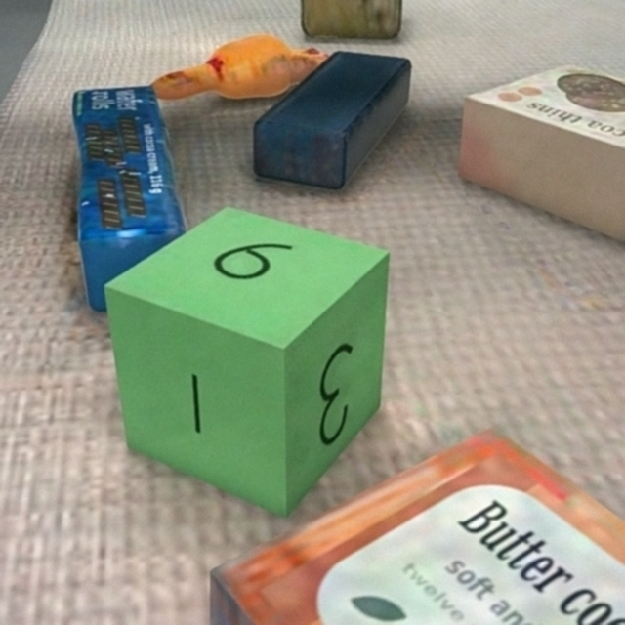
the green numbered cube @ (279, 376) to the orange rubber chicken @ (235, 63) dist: 16.0 inches
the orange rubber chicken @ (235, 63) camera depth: 24.0 inches
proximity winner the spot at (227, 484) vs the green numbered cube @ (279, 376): the green numbered cube @ (279, 376)
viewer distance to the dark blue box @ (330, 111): 20.3 inches
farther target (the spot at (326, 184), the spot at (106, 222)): the spot at (326, 184)
